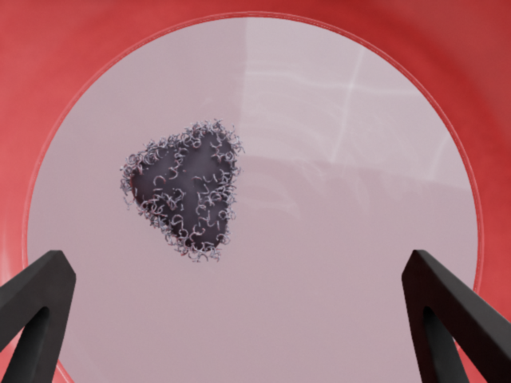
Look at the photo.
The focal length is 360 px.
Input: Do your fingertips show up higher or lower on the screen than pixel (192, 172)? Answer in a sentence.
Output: The fingertips are lower in the camera image.
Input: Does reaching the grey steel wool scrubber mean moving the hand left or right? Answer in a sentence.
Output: I'm going with left.
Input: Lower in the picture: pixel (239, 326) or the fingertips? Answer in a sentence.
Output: In the picture, pixel (239, 326) appears lower than the fingertips.
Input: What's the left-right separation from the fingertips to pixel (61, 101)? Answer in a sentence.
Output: My estimate is 11.2 centimetres left.
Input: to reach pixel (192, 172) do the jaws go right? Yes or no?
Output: No.
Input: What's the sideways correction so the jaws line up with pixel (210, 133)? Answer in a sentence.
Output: It's 2.1 centimetres left.
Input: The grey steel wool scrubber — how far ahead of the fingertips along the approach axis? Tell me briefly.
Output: 7.9 centimetres in the pointing direction.
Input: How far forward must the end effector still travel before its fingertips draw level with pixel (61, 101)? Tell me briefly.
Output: Approximately 13.3 centimetres.
